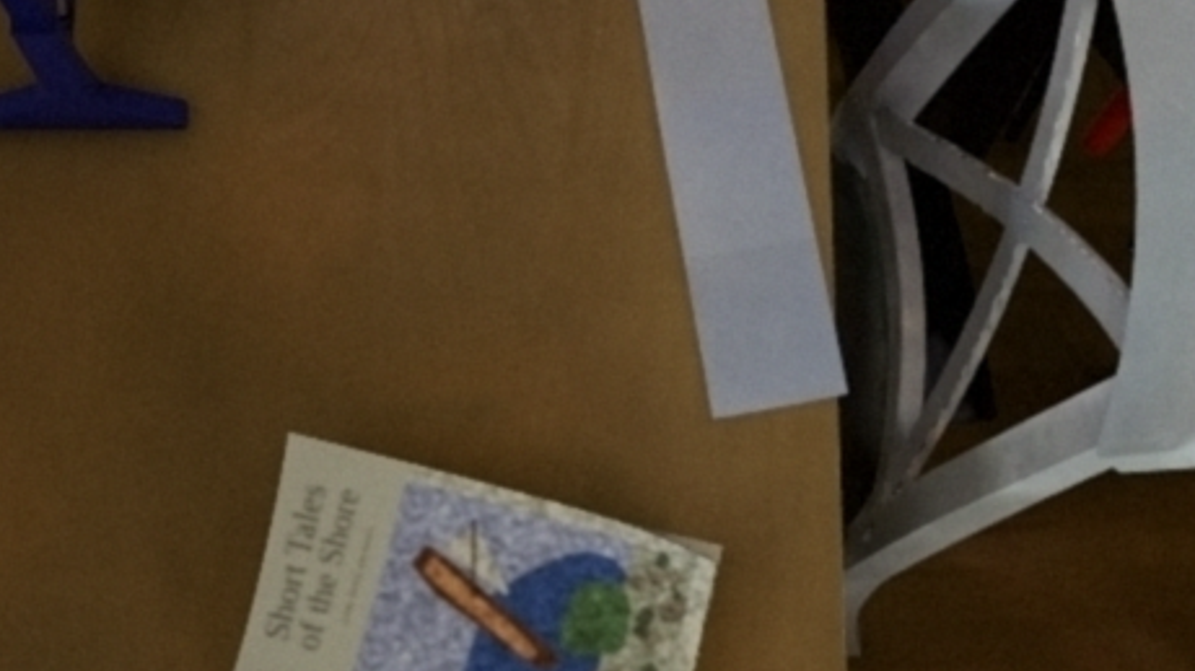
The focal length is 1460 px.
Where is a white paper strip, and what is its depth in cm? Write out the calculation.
Position in the image: (747, 275)
Endpoints: (658, 114), (784, 91)
Apparent size = √((784 - 658)² + (114 - 91)²) = 128 px
Physical size ≈ 7.3 cm
Distance from the camera = focal length · physical size / apparent size = 1460 · 7.3 / 128 = 83.3 cm
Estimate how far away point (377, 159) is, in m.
0.778
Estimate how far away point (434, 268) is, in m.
0.766
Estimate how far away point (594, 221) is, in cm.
78.8
